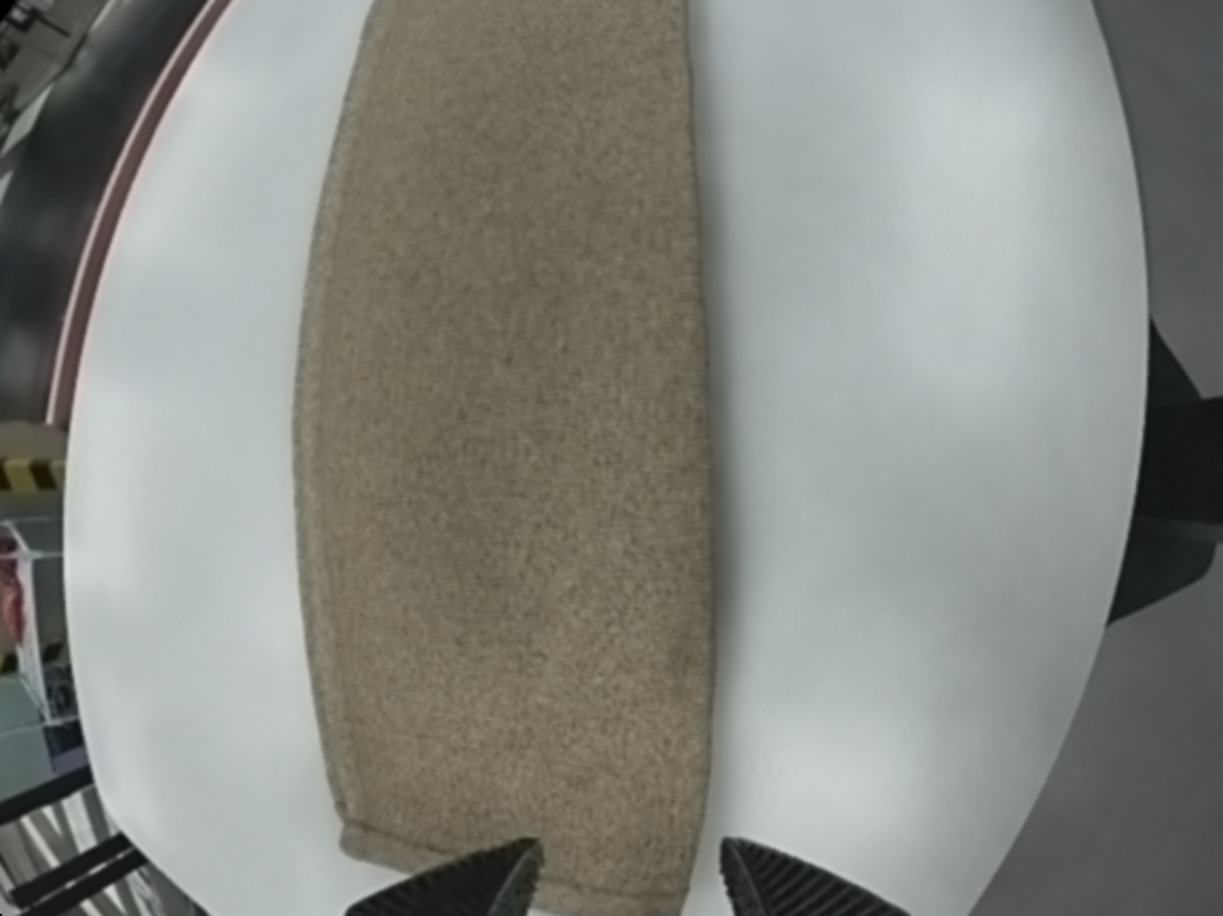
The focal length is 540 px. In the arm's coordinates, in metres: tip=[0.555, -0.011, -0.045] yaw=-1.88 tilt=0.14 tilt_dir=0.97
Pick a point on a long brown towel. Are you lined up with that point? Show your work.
Long brown towel: at (549, 259)
Going straight down, the gripper lands at: (651, 762)
Error right in the picture ~ -0.036 m
Error up in the picture ~ 0.167 m
Picture right, in the arm's axes = (cos(yaw), sin(yaw)) = (cos(-1.88), sin(-1.88)) = (-0.304, -0.953)
Picture up, in the arm's axes = (-sin(yaw), cos(yaw)) = (0.953, -0.304)
Move = error right * picture right + error up * picture up = -0.036 * (-0.304, -0.953) + 0.167 * (0.953, -0.304) = (0.170, -0.016) m
Target = tip + move = (0.555, -0.011) + (0.170, -0.016) = (0.725, -0.027) m
Length of the move = sqrt(0.170**2 + (-0.016)**2) = 0.171 m
Lined up (within 0.02 m)? 0.171 >= 0.02, so no
